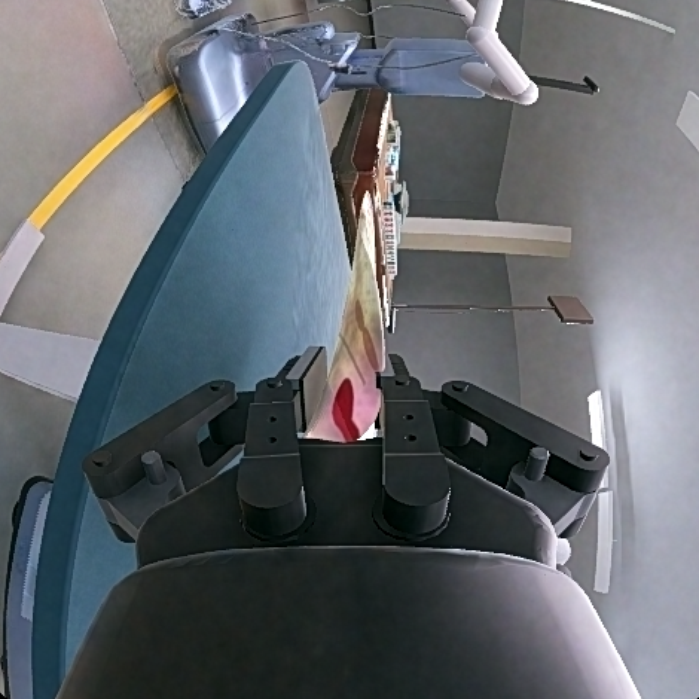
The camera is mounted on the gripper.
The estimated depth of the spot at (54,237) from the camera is 67 centimeters.
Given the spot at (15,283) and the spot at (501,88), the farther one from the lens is the spot at (501,88).
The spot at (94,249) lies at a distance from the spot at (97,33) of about 66 centimeters.
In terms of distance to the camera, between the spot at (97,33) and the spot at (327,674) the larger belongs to the spot at (97,33).
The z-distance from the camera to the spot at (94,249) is 82 centimeters.
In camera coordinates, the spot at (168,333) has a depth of 18 centimeters.
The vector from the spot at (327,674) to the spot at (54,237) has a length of 104 centimeters.
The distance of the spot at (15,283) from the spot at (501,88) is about 148 centimeters.
